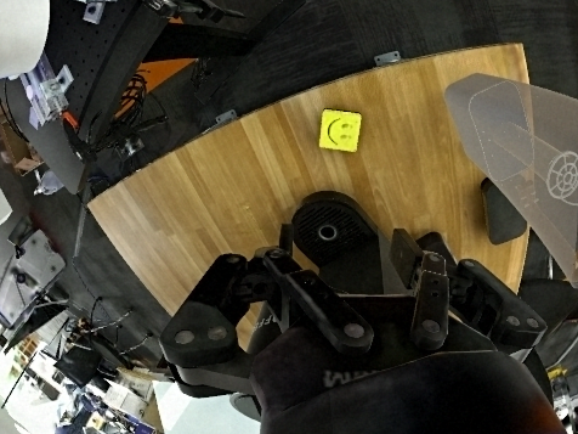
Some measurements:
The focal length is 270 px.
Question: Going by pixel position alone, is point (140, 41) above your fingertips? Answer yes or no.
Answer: Yes

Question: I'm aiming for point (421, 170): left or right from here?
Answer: Right

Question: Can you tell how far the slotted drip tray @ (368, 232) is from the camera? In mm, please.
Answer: 407 mm

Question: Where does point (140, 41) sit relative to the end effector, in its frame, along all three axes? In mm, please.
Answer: Left 230 mm, up 191 mm and forward 168 mm

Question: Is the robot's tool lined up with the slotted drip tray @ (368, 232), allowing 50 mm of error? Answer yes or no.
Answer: No

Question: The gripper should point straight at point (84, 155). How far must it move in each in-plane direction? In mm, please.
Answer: Left 348 mm and up 48 mm

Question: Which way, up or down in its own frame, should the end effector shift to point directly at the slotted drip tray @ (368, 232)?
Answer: Down

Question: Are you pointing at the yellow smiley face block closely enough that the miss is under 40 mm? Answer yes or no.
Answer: No

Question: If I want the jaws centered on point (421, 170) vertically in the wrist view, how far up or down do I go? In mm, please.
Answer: Up 7 mm

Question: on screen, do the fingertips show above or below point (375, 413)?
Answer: Above

